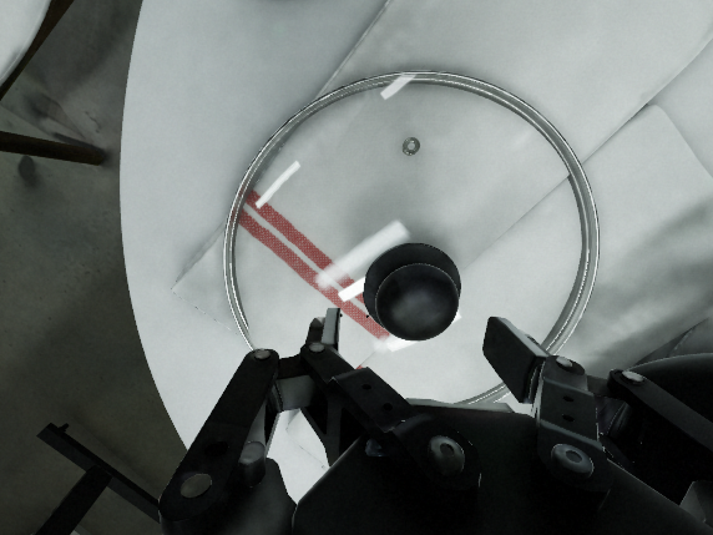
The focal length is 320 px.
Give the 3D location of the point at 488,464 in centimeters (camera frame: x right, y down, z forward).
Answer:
(2.9, 4.5, 7.5)

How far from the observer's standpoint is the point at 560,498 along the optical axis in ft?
0.212

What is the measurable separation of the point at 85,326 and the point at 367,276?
124.7 centimetres

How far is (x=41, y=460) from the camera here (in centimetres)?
119.5

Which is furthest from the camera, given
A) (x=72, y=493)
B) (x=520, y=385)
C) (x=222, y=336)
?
(x=72, y=493)

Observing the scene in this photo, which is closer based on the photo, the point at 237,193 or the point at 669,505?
the point at 669,505

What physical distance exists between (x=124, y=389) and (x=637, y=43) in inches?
57.27

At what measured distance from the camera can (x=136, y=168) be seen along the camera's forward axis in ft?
0.682

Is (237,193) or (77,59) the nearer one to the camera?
(237,193)

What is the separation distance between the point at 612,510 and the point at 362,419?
0.052 metres

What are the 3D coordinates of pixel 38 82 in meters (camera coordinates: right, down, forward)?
(-0.844, -0.484, 0.797)

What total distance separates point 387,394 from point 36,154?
1017 millimetres

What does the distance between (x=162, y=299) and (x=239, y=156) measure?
0.413ft

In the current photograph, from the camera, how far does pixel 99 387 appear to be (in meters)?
1.090

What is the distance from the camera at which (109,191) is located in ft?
2.901

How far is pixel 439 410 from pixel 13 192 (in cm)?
132.8

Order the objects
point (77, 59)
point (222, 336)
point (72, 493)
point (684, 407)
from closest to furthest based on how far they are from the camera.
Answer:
1. point (684, 407)
2. point (222, 336)
3. point (77, 59)
4. point (72, 493)

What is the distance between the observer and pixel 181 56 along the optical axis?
0.188 meters

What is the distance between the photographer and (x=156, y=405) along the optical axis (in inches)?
43.92

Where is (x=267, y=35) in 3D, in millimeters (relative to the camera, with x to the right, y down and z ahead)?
(-54, -136, 186)

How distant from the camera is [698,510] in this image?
77mm

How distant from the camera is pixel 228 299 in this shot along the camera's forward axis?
21.9 centimetres

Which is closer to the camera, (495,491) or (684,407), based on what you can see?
(495,491)
